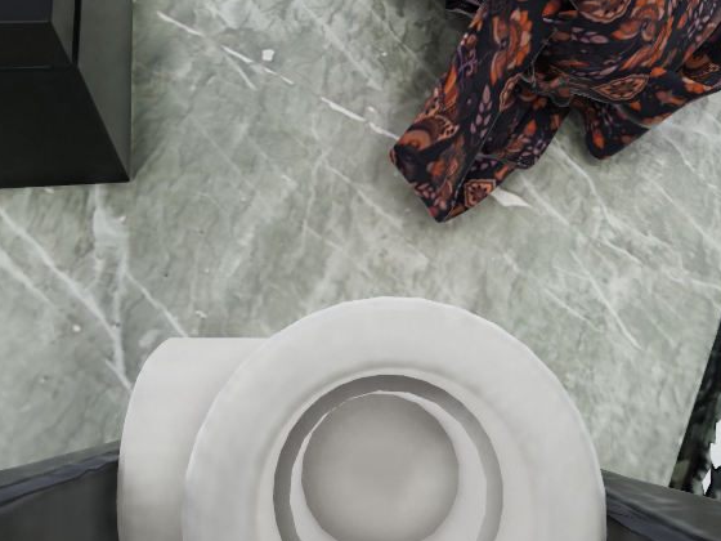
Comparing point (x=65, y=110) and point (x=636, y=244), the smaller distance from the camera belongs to point (x=65, y=110).
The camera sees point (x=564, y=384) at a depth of twenty-seven centimetres.
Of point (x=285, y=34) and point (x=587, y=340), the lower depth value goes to point (x=587, y=340).
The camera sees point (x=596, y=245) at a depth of thirty centimetres.
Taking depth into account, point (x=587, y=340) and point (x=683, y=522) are twenty-five centimetres apart.
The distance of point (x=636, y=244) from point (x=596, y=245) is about two centimetres.
